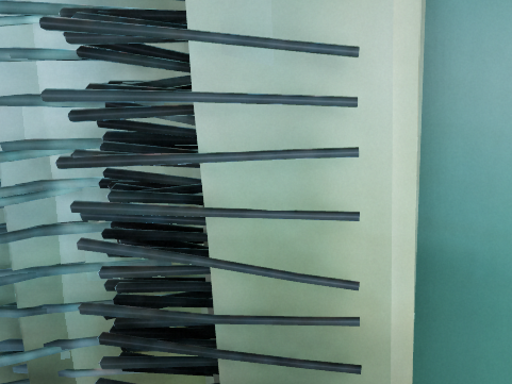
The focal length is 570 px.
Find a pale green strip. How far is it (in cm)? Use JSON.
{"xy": [326, 22], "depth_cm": 7.6}
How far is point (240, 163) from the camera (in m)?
0.080
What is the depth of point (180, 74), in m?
0.112
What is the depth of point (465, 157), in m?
0.117
